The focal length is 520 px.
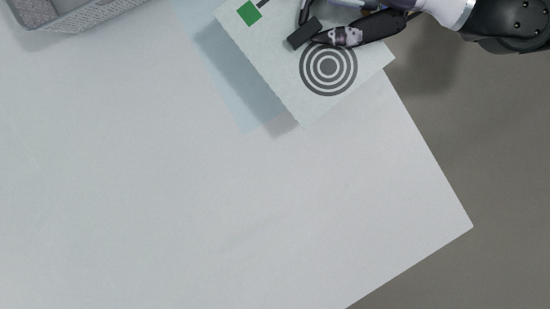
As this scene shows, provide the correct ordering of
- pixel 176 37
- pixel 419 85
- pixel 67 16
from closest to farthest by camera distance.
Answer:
pixel 67 16
pixel 176 37
pixel 419 85

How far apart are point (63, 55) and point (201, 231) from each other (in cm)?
32.0

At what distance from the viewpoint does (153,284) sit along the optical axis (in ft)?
2.508

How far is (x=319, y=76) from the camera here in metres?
0.599

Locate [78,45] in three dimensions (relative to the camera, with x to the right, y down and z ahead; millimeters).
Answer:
(-279, -155, 736)

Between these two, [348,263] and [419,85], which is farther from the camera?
[419,85]

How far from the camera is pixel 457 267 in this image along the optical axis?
1.511m

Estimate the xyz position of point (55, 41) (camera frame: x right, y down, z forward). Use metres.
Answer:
(-0.312, -0.161, 0.736)

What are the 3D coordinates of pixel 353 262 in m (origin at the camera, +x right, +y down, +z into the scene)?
(0.114, 0.157, 0.750)

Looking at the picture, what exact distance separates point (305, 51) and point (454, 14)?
0.541 ft

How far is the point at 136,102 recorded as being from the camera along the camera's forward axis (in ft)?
2.428

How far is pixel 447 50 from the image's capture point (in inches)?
57.24

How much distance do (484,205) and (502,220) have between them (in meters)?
0.069

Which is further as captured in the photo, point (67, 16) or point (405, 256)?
point (405, 256)

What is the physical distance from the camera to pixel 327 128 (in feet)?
2.405

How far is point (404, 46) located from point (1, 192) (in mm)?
1097

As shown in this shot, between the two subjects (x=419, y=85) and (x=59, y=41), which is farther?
(x=419, y=85)

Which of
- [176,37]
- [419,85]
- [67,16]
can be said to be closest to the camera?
[67,16]

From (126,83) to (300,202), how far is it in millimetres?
302

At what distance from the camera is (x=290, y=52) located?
597mm

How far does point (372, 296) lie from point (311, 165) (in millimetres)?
917

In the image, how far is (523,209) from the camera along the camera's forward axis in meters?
1.488

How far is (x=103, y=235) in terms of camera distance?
2.495 ft
